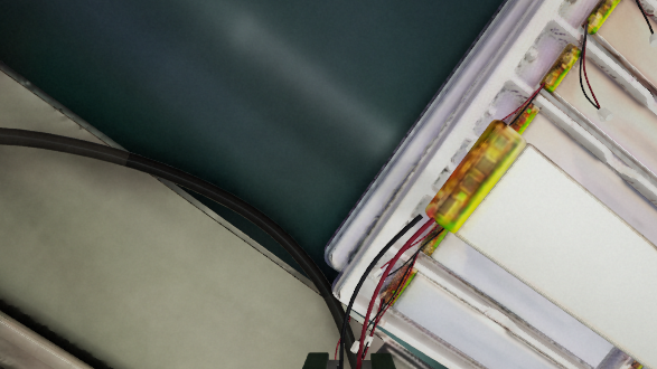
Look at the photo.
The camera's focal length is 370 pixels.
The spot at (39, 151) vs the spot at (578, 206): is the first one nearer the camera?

no

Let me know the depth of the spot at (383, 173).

I'd estimate 19.3 centimetres.

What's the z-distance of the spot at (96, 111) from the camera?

About 19.9 centimetres from the camera.

